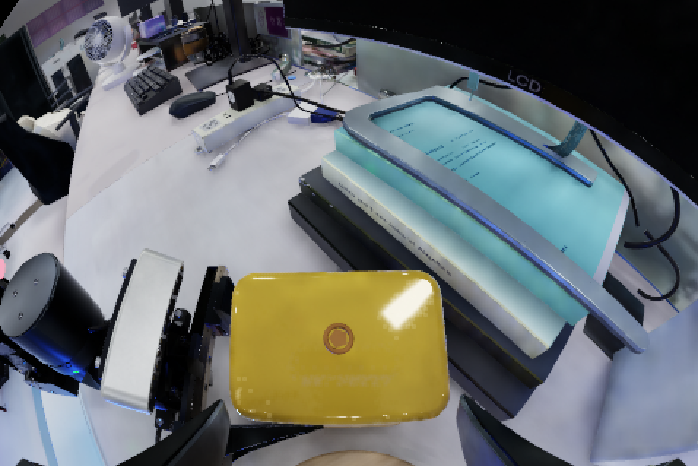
### Tell me if the tool tip is pointed at the book at pixel column 381, row 206 with no more than 3.6 cm of miss. Return a boolean.
False

### Tell me if the tool tip is pointed at the surface at column 343, row 193 with no more than 2.8 cm of miss. Return a boolean.
False

### Tell me if the tool tip is pointed at the black book at pixel column 351, row 212 with no more than 2 cm of miss. Return a boolean.
False

